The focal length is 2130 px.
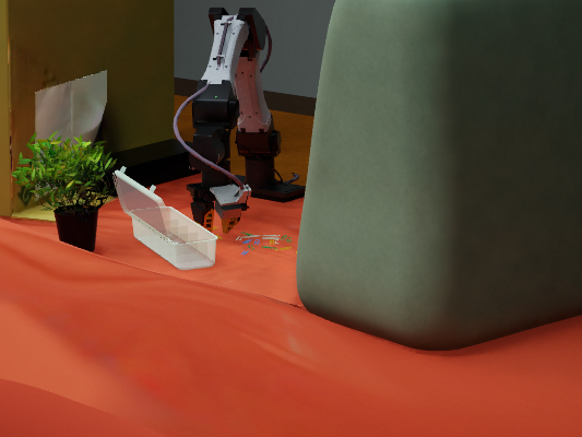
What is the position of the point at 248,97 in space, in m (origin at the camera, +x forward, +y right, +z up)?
(4.341, -0.087, 0.246)

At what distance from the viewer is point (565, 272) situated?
351.5 cm

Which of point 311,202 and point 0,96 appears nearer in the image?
point 311,202

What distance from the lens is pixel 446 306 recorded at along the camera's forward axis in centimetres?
337.2

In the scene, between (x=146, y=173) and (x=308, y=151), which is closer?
(x=146, y=173)

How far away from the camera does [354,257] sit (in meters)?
3.46

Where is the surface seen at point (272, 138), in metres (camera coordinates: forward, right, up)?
(4.417, -0.039, 0.167)

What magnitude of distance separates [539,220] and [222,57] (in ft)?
2.96

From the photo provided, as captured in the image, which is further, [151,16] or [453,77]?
[151,16]

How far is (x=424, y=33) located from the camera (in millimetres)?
3263

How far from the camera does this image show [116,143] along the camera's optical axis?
4.72 metres

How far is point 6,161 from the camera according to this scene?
431.0 cm

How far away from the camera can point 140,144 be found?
4829mm

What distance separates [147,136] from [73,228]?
857 millimetres

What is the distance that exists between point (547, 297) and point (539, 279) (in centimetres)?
4.0

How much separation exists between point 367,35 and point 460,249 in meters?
0.37

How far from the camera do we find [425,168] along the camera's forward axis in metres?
3.33
